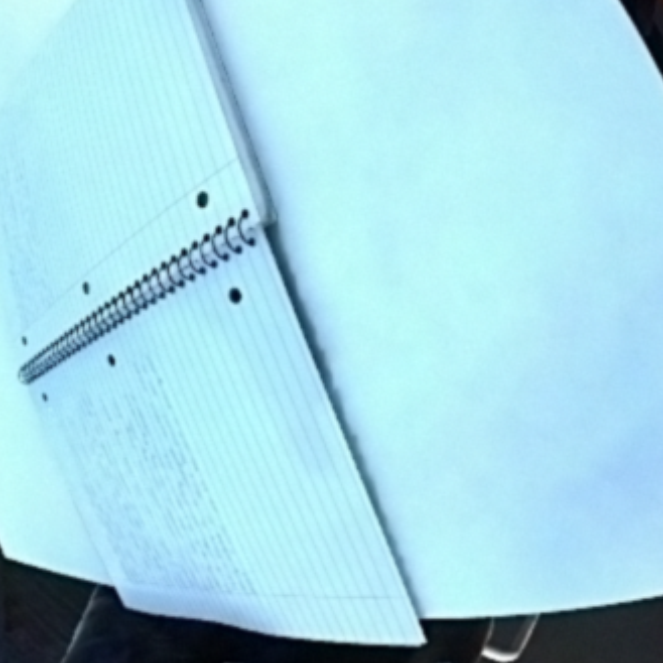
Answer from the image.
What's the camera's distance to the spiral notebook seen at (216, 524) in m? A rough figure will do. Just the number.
0.25
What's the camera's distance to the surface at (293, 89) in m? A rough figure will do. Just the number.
0.18
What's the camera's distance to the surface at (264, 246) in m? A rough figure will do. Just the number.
0.20
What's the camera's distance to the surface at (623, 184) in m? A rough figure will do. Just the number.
0.13
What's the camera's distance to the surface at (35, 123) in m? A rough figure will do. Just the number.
0.27
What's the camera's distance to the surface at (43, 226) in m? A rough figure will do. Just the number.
0.28
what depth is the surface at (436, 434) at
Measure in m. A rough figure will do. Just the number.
0.18
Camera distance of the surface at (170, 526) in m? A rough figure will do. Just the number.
0.27
